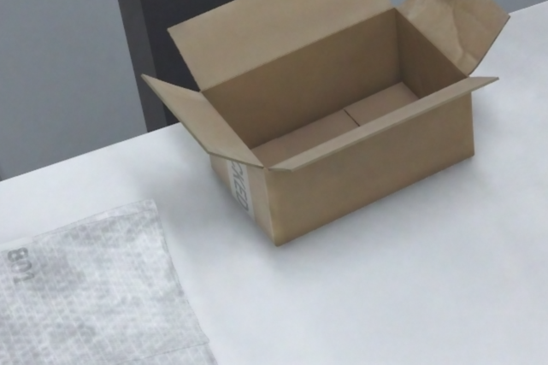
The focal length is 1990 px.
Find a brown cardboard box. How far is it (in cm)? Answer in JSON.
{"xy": [312, 150], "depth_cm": 182.3}
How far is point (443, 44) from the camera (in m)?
1.926
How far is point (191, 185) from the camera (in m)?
1.975
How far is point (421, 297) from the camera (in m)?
1.819
